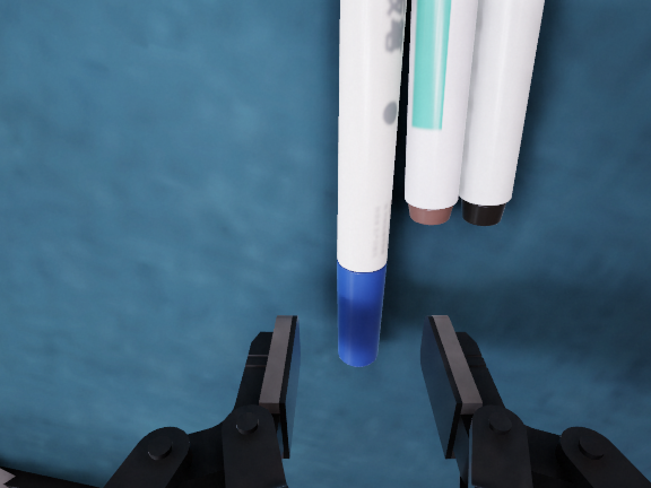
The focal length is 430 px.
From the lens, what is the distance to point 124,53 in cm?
12.5

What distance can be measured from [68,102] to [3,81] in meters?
0.018

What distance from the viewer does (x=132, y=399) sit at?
195 mm

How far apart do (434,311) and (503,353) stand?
0.125 feet

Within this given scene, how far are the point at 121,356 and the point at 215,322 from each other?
0.149 feet

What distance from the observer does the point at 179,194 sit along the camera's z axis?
5.76 inches

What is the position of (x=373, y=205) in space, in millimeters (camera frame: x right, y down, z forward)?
(14, -12, 129)

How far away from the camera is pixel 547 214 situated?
5.81 inches

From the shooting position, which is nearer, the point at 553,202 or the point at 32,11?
the point at 32,11

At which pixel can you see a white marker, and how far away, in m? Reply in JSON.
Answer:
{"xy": [446, 55], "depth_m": 0.108}

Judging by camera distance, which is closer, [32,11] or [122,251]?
[32,11]

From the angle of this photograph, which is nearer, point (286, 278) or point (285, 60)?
point (285, 60)

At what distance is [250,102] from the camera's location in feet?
0.430

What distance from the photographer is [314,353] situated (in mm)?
180

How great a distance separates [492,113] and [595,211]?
62mm

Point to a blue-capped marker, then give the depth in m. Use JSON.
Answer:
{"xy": [371, 76], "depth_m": 0.111}

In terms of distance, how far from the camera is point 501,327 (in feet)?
0.564

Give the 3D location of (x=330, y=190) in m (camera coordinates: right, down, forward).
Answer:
(0.002, -0.018, 0.145)

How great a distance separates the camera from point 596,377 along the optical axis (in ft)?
0.606
